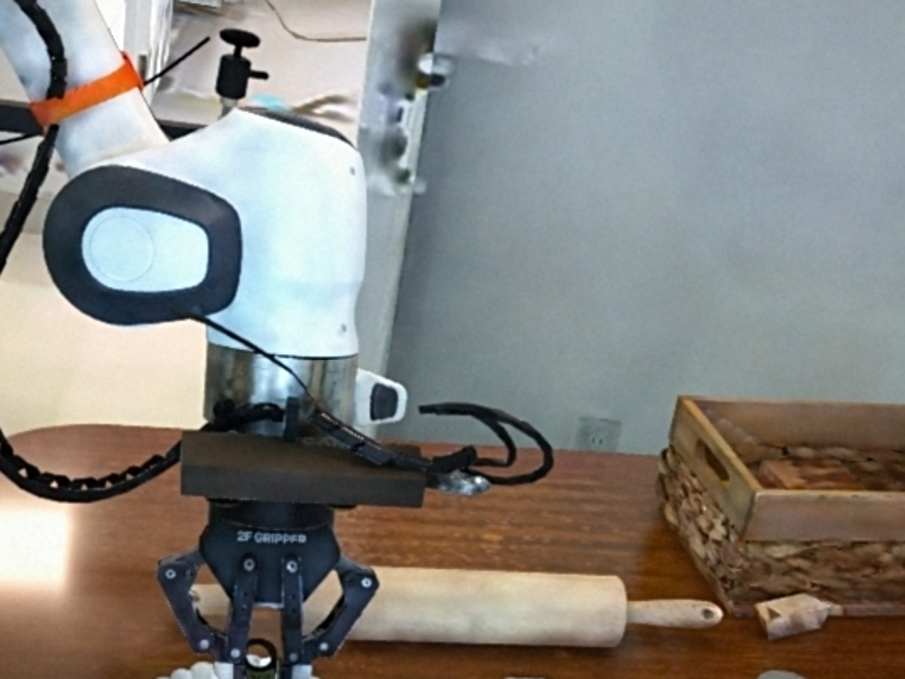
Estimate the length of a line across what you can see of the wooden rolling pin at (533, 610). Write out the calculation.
True size ≈ 5.8 cm
Edge pixels: (533, 645), (535, 572)
Size in the image = √((535 - 533)² + (645 - 572)²) = 73 px
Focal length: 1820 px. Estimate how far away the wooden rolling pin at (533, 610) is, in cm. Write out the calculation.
Distance = focal length · true size / size in the image = 1820 · 5.8 / 73 = 144.6 cm
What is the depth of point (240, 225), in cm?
100.1
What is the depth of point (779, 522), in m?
1.55
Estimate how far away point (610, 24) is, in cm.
283.6
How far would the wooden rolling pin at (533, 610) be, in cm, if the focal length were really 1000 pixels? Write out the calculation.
Distance = focal length · true size / size in the image = 1000 · 5.8 / 73 = 79.5 cm
